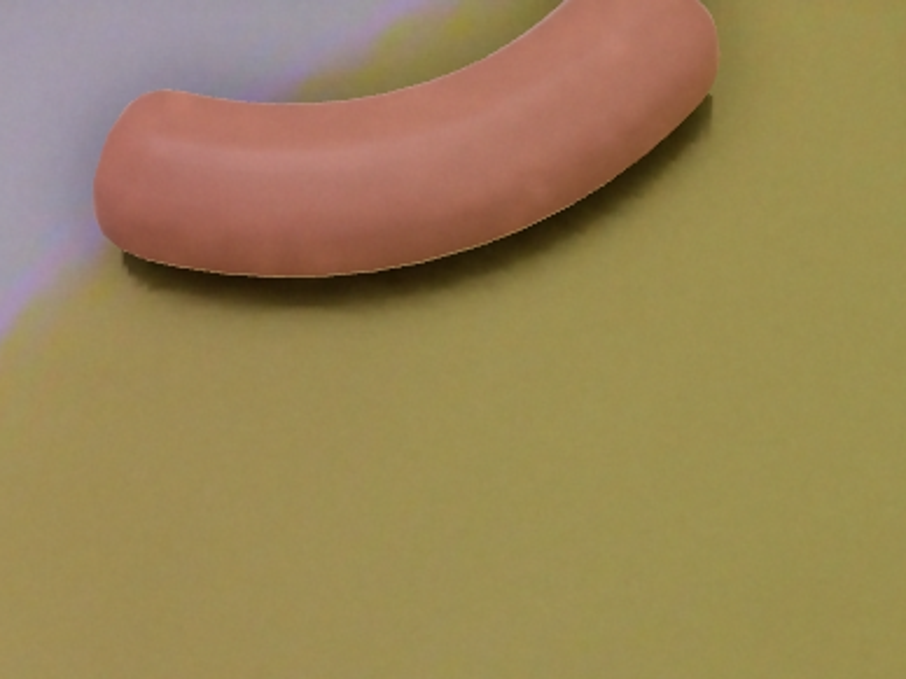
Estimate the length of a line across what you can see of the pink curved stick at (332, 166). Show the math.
Physical span ~ 6.8 cm
Edges: (95, 219), (714, 83)
Apparent span = sqrt((714 - 95)**2 + (219 - 83)**2) = 634 px
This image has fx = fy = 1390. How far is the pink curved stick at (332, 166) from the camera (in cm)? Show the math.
Distance = focal length * physical span / apparent span = 1390 * 6.8 / 634 = 14.9 cm
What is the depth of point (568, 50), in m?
0.145
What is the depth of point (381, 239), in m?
0.145
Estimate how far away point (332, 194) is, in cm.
14.2
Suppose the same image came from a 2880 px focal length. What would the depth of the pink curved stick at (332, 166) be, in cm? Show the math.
Distance = focal length * physical span / apparent span = 2880 * 6.8 / 634 = 30.9 cm
